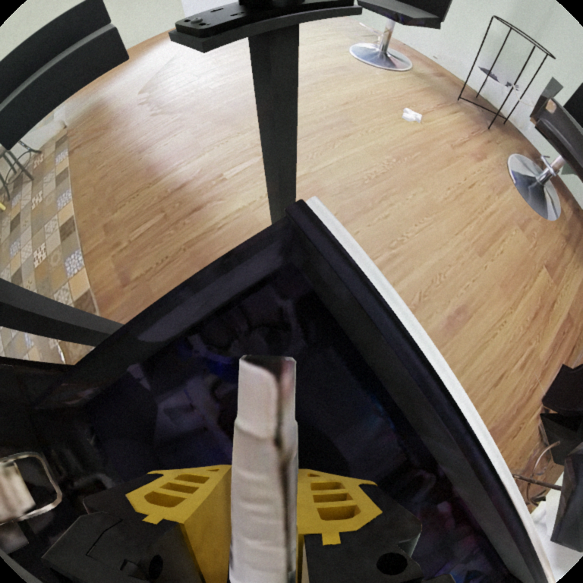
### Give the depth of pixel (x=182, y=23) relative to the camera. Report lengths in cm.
Approximately 15.2 centimetres

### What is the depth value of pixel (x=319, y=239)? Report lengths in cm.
Approximately 12.0 centimetres

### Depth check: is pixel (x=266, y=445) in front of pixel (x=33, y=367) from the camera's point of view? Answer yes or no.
Yes

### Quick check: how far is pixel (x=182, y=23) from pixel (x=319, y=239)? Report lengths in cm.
Approximately 26.0 centimetres

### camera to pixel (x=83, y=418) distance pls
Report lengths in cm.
Approximately 14.3 centimetres

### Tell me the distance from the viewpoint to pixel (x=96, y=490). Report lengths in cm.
Approximately 10.7 centimetres

